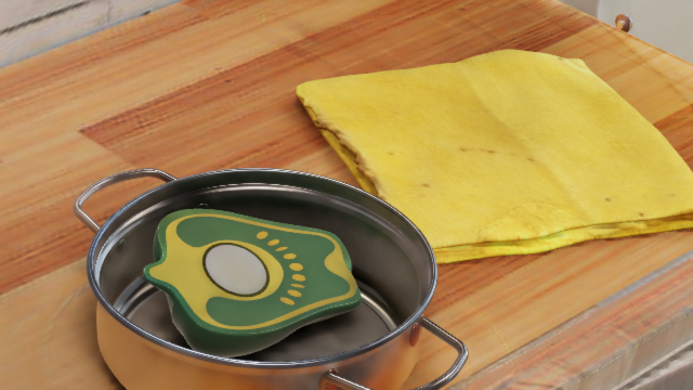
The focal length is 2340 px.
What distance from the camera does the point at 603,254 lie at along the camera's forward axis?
0.735m

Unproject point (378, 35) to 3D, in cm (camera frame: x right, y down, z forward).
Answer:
(1.2, -5.8, 85.3)

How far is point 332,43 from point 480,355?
0.195 m

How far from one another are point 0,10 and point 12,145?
0.058m

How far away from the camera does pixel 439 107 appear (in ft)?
2.621

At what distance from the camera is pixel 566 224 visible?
739mm

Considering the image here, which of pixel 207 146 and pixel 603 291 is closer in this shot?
pixel 603 291

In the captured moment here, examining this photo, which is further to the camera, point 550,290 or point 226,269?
point 550,290

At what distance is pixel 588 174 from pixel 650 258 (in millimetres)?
44

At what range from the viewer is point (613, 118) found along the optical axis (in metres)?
0.795

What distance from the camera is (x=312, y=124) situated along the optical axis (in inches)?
31.28

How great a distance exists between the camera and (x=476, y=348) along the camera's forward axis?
687mm

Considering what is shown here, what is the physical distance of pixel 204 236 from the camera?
0.679 metres

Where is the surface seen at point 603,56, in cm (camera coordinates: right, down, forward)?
(9.3, -5.0, 84.9)

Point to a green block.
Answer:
(262,273)

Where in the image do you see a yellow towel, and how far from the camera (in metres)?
[485, 141], 0.780 metres

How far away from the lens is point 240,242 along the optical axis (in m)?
0.682

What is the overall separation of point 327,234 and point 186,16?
0.185 m

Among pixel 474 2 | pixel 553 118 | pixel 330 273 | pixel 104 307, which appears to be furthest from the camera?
pixel 474 2
